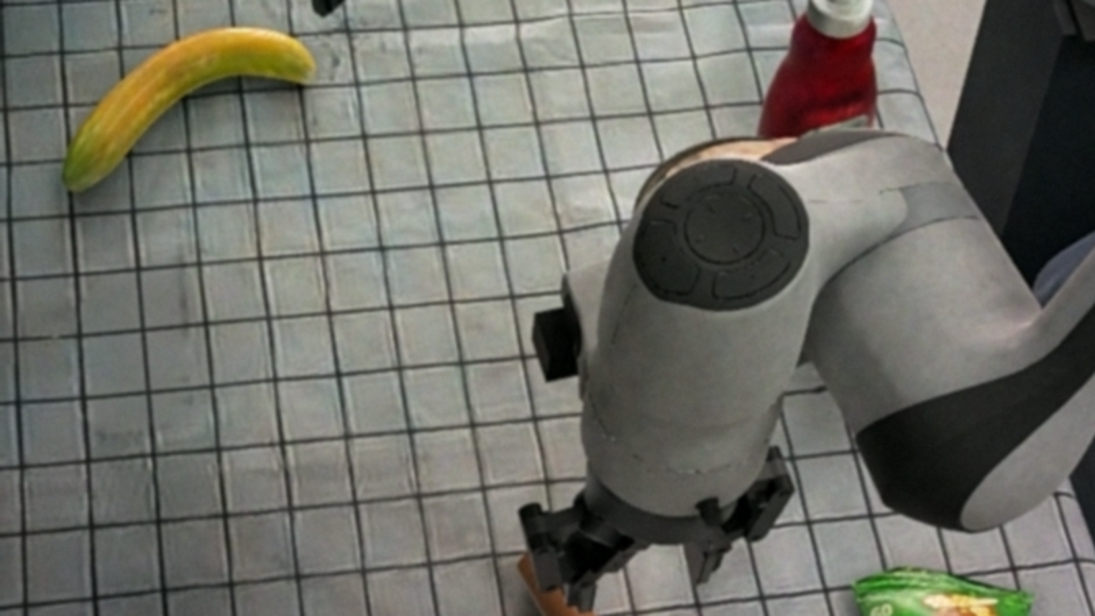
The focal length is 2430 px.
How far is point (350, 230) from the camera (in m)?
1.552
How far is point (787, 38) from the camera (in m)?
1.670
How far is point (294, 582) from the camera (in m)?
1.401
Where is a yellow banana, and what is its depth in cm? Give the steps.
Position in the image: (145, 92)
Opposite edges: (70, 143), (292, 39)
Size in pixels = √((292 - 70)² + (143 - 39)²) = 245 px
Actual size ≈ 16.3 cm
Depth = focal length × actual size / size in pixels = 2430 × 16.3 / 245 = 161.7 cm
